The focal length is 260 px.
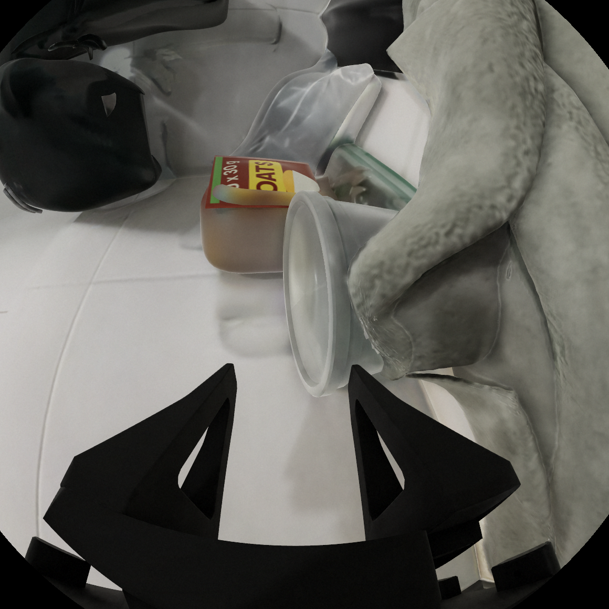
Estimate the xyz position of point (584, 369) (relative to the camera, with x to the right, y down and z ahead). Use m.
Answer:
(0.087, 0.022, 0.047)

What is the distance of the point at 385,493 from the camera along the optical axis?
0.075 metres

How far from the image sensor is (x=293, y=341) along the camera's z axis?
0.194 m

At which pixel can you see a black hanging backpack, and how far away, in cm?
(78, 148), 17.4 cm

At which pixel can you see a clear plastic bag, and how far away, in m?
[312,116], 0.232 m

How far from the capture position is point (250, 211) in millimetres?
171

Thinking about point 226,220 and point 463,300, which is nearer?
point 463,300

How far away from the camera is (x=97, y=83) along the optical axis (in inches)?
5.98

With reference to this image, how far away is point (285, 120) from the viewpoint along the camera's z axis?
24.5 centimetres

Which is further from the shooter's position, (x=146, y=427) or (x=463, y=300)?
(x=463, y=300)

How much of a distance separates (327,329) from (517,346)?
3.56 inches

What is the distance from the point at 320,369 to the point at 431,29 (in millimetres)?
187

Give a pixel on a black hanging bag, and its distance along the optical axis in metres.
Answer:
(190, 15), 0.140 metres

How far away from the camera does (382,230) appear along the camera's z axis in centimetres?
10.9

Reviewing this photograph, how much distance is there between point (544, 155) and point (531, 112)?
18 millimetres

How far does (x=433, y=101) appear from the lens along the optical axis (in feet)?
0.338

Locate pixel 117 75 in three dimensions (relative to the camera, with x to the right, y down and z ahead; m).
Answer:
(-0.244, -0.295, 0.184)

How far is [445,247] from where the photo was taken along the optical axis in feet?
0.234

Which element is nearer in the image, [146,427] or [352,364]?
[146,427]

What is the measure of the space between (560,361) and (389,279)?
0.078 m
